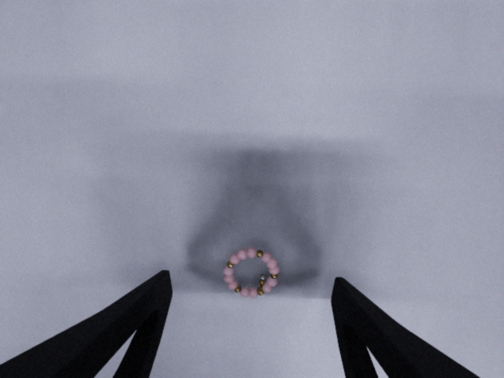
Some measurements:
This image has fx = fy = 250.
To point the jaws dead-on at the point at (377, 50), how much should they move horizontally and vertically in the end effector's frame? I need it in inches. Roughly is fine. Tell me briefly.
You'd move 2 inches right and 4 inches up.
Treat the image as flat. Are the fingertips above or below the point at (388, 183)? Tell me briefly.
In the image, the fingertips are below the point at (388, 183).
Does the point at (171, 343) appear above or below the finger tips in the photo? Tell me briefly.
The point at (171, 343) appears below the finger tips in the photo.
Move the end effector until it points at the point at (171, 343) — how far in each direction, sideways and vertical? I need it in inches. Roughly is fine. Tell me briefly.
Shift it 2 inches left and 2 inches down.
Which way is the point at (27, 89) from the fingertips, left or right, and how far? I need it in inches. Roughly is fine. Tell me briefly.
I'd say 3 inches left.
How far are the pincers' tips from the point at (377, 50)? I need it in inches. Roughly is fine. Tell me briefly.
The point at (377, 50) is 4 inches away.
